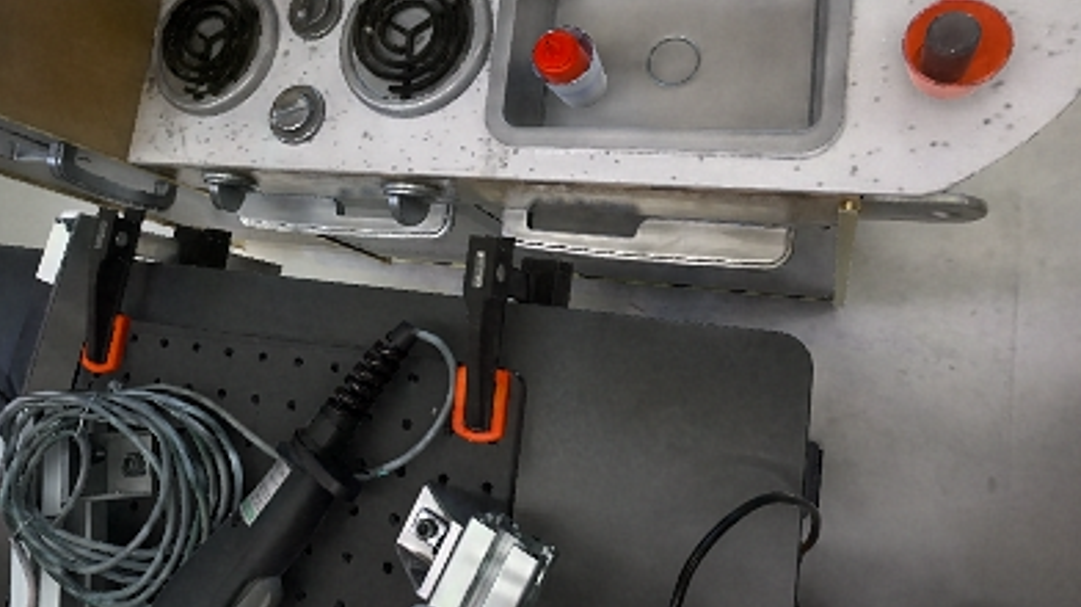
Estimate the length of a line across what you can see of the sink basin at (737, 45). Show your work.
Actual size ~ 25.0 cm
Edges: (496, 17), (849, 26)
Apparent size = sqrt((849 - 496)**2 + (26 - 17)**2) = 353 px
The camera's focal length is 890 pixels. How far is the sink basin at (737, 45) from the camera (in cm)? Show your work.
Distance from the camera = focal length * actual size / apparent size = 890 * 25.0 / 353 = 63.0 cm
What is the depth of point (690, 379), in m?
0.445
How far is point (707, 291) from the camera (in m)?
1.131
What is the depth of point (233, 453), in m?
0.518
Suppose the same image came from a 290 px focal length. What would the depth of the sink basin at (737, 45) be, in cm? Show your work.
Distance from the camera = focal length * actual size / apparent size = 290 * 25.0 / 353 = 20.5 cm
